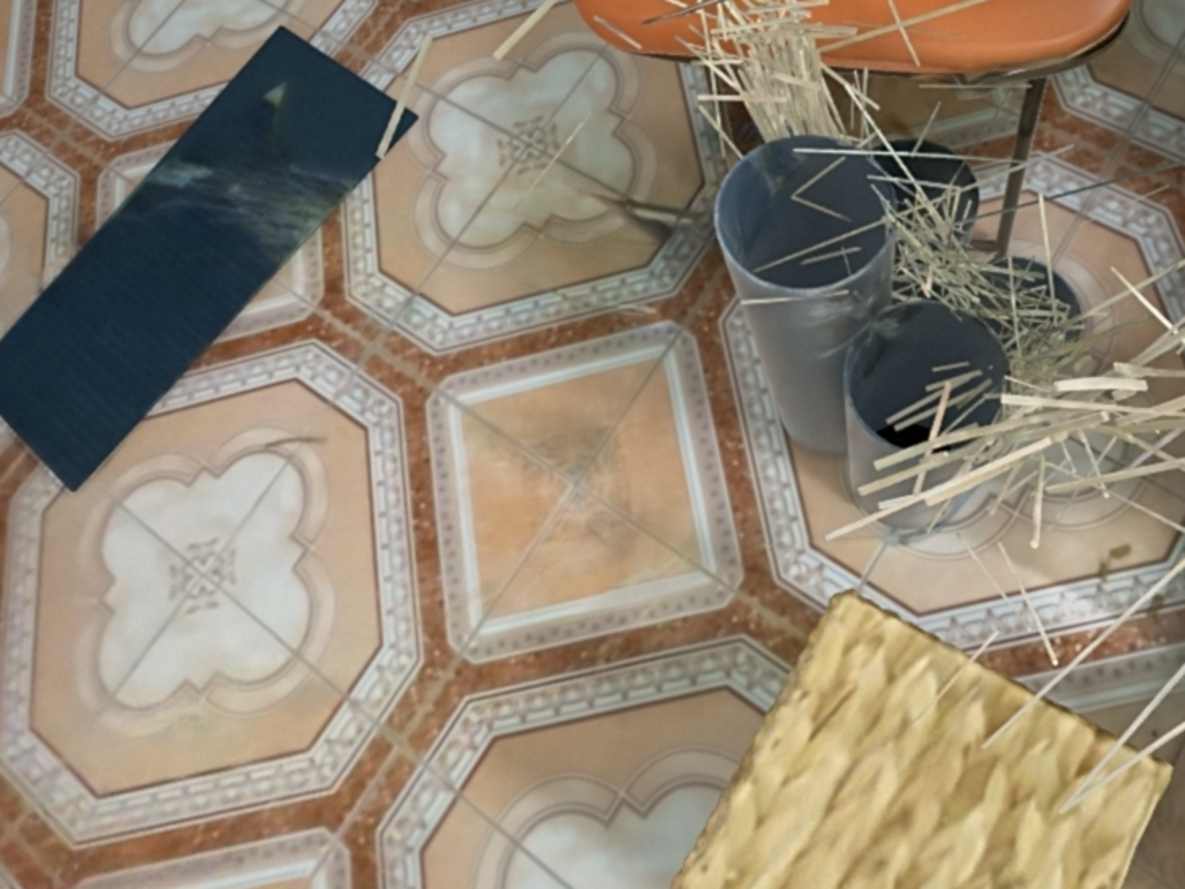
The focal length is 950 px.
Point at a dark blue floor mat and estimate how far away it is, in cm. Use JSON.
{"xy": [89, 391], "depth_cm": 113.2}
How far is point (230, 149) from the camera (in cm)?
122.6
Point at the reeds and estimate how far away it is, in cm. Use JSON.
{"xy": [1043, 374], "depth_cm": 59.6}
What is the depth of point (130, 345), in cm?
114.6
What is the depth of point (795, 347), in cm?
64.9
